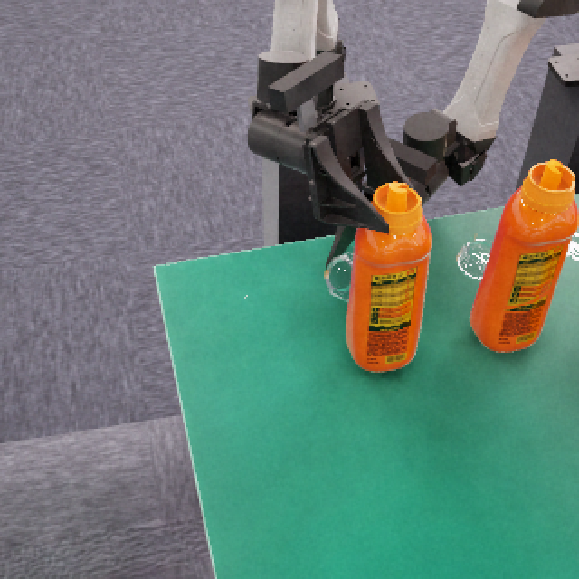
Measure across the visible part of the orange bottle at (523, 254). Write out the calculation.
True size ≈ 8.9 cm
Edges: (492, 244), (562, 268)
Size in pixels = √((562 − 492)² + (268 − 244)²) = 74 px
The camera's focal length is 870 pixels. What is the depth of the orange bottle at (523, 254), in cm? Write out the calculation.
Distance = focal length × true size / size in pixels = 870 × 8.9 / 74 = 104.6 cm
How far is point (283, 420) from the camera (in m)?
1.055
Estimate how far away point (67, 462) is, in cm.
187.5
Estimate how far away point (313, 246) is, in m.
1.251
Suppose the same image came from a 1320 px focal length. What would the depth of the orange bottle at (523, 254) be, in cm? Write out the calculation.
Distance = focal length × true size / size in pixels = 1320 × 8.9 / 74 = 158.8 cm
